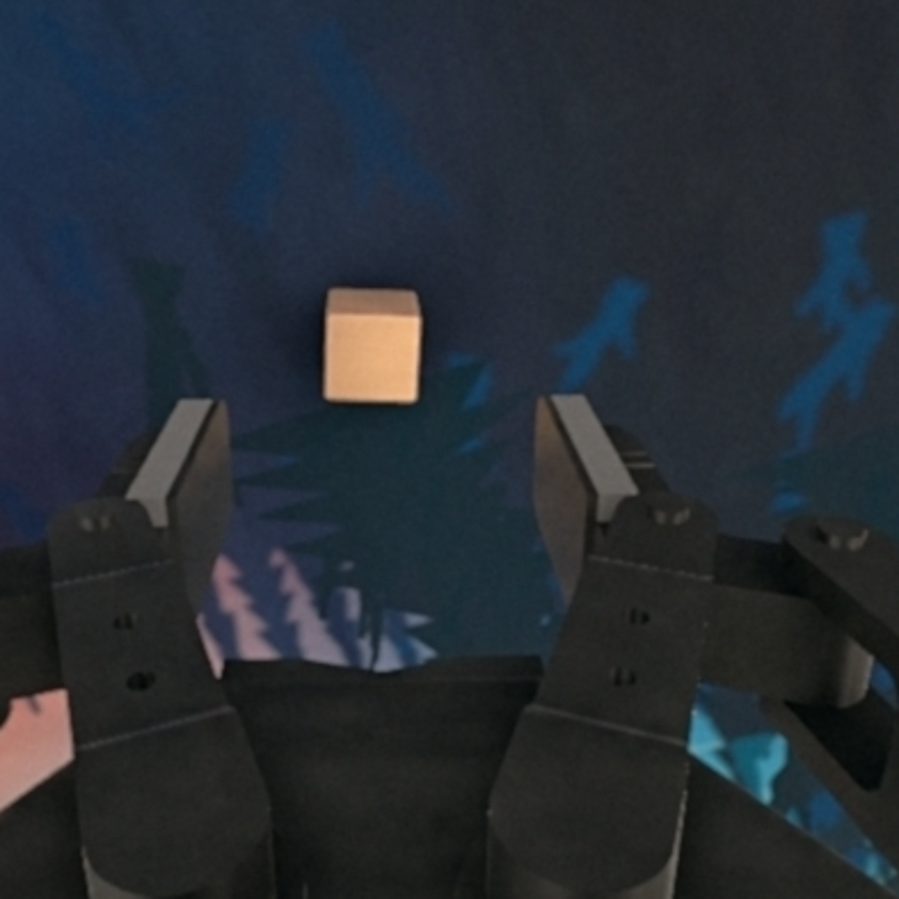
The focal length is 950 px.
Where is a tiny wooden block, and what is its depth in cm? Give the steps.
Location: (390, 341)
Edge pixels: (371, 291), (371, 400)
Span in the image = 400 - 291 = 109 px
Real span ≈ 2.5 cm
Depth = focal length × real span / span in the image = 950 × 2.5 / 109 = 21.8 cm
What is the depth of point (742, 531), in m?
0.244
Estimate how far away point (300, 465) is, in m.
0.234
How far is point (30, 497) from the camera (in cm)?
23.5
